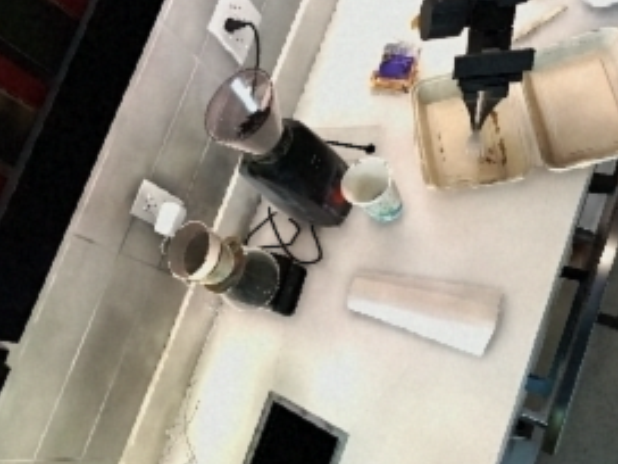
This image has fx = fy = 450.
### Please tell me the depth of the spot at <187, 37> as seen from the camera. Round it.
It's 83 cm away.

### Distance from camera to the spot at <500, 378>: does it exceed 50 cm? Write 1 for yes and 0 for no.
1

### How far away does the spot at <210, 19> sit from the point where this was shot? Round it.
The spot at <210, 19> sits about 87 cm away.

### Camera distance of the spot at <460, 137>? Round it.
89 cm or so.

